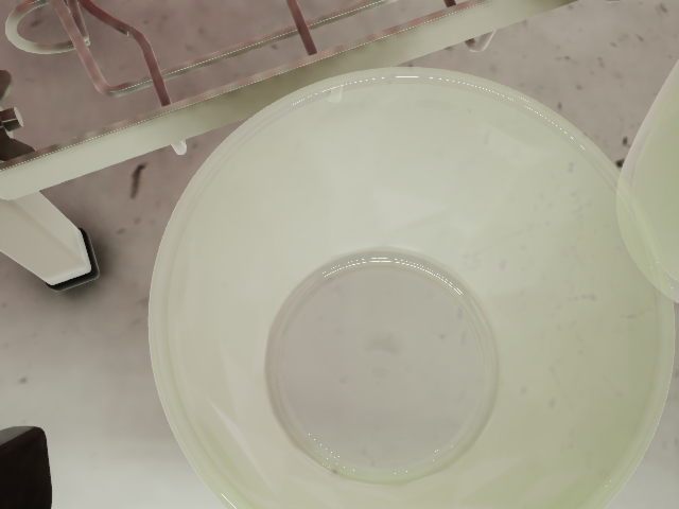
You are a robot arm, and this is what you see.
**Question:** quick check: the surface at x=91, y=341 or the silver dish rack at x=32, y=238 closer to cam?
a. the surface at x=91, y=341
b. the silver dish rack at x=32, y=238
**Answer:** b

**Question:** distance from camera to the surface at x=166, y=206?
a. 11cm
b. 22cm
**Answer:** b

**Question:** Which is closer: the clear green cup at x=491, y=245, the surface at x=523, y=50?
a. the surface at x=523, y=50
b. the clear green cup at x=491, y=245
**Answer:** b

